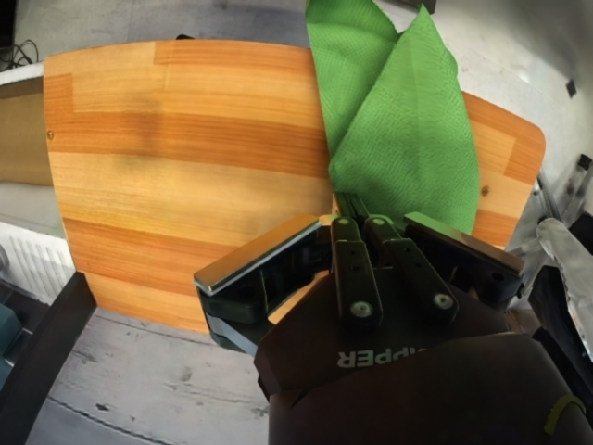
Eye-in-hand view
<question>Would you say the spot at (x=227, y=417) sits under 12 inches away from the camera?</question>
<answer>Yes</answer>
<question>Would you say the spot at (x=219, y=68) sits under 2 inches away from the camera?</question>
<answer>No</answer>
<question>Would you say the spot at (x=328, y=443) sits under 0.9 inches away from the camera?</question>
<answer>No</answer>
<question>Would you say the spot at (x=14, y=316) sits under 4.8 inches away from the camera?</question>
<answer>No</answer>
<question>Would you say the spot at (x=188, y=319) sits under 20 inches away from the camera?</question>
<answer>Yes</answer>
